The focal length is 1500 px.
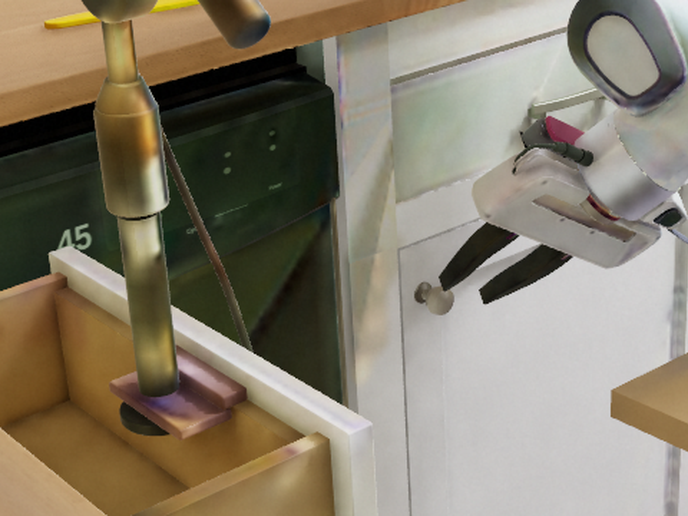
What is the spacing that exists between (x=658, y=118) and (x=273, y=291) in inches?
14.25

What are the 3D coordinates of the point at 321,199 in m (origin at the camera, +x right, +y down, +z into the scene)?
(-0.019, -0.051, 1.312)

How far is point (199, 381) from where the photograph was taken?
898 millimetres

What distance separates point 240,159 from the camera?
1236 millimetres

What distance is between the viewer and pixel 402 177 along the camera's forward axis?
4.539ft

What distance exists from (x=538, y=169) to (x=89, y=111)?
37.3cm

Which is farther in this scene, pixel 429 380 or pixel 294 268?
pixel 429 380

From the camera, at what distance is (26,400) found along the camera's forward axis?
3.478 feet

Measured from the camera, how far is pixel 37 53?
117.2 cm

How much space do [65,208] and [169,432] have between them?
1.050 feet

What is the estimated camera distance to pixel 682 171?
4.125 ft

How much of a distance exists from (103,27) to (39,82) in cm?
30.3

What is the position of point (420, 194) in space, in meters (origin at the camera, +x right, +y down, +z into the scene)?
(0.072, -0.060, 1.405)

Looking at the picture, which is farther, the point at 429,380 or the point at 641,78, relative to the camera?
the point at 429,380

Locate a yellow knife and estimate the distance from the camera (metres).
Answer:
[73,19], 1.239 metres

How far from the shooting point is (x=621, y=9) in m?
1.210

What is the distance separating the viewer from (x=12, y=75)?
1123 millimetres

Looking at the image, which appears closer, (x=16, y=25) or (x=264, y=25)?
(x=264, y=25)
